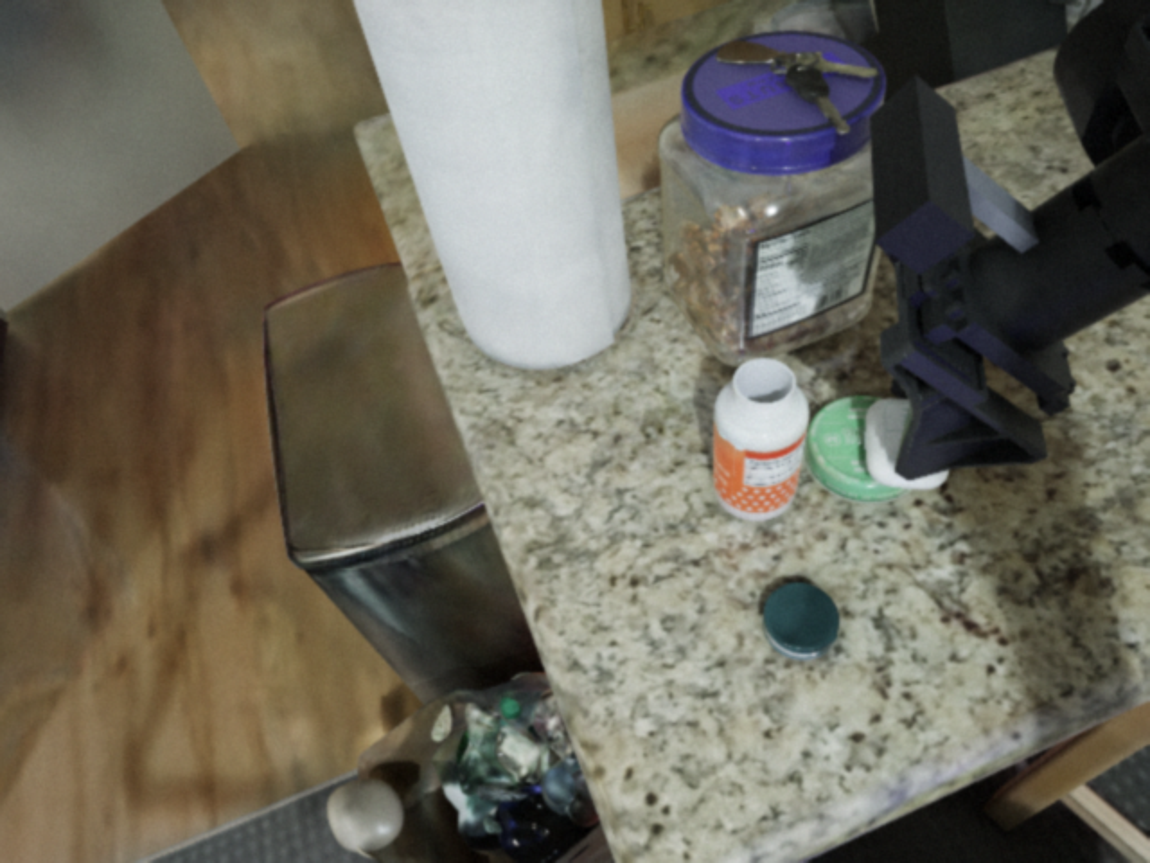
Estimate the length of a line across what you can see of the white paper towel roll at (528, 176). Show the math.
Real size ≈ 12.8 cm
Endpoints: (415, 188), (618, 167)
Size in pixels = √((618 - 415)² + (188 - 167)²) = 204 px
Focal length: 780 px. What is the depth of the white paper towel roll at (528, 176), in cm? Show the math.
Depth = focal length × real size / size in pixels = 780 × 12.8 / 204 = 48.9 cm
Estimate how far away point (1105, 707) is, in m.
0.39
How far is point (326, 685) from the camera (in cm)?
146.7
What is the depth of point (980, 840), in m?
1.18
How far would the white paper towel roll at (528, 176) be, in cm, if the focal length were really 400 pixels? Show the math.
Depth = focal length × real size / size in pixels = 400 × 12.8 / 204 = 25.1 cm
